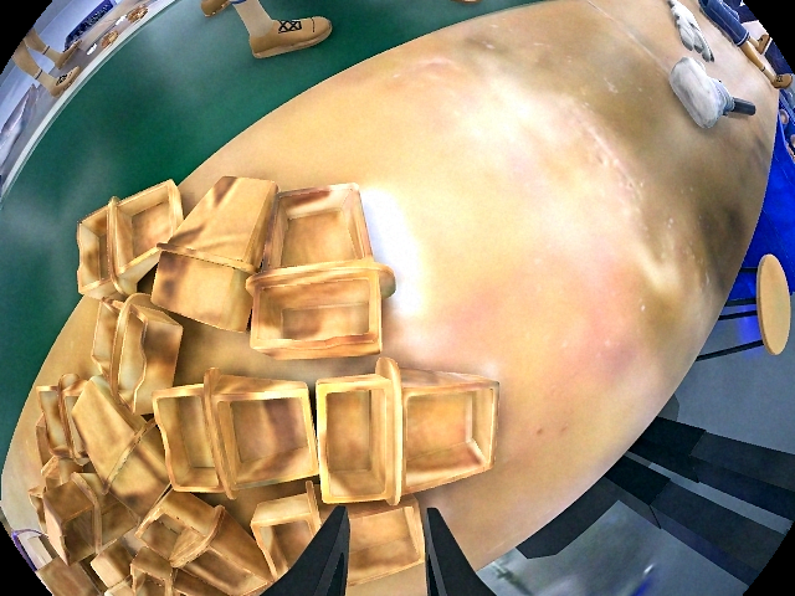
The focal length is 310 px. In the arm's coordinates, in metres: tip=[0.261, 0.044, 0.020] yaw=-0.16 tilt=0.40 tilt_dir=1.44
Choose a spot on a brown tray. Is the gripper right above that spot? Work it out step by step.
Brown tray: at (454, 421)
Spot straight below the gripper: (390, 466)
Gap right in the image ≈ 0.032 m
Gap up in the image ≈ 0.013 m
Image right, in the arm's axes = (cos(yaw), sin(yaw)) = (cos(-0.16), sin(-0.16)) = (0.987, -0.159)
Image up, in the arm's axes = (-sin(yaw), cos(yaw)) = (0.159, 0.987)
Move = gap right × image right + gap up × image up = 0.032 × (0.987, -0.159) + 0.013 × (0.159, 0.987) = (0.034, 0.008) m
Target = tip + move = (0.261, 0.044) + (0.034, 0.008) = (0.295, 0.052) m
Distance to move = √(0.034² + 0.008²) = 0.035 m
Lined up (within 0.02 m)? 0.035 ≥ 0.02, so no
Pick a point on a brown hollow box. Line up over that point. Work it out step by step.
Brown hollow box: at (317, 258)
Spot straight below the gripper: (390, 466)
Gap right in the image ≈ -0.040 m
Gap up in the image ≈ 0.100 m
Image right, in the arm's axes = (cos(yaw), sin(yaw)) = (cos(-0.16), sin(-0.16)) = (0.987, -0.159)
Image up, in the arm's axes = (-sin(yaw), cos(yaw)) = (0.159, 0.987)
Move = gap right × image right + gap up × image up = -0.040 × (0.987, -0.159) + 0.100 × (0.159, 0.987) = (-0.024, 0.105) m
Target = tip + move = (0.261, 0.044) + (-0.024, 0.105) = (0.237, 0.149) m
Distance to move = √((-0.024)² + 0.105²) = 0.108 m
Already lined up (within 0.02 m)? 0.108 ≥ 0.02, so no
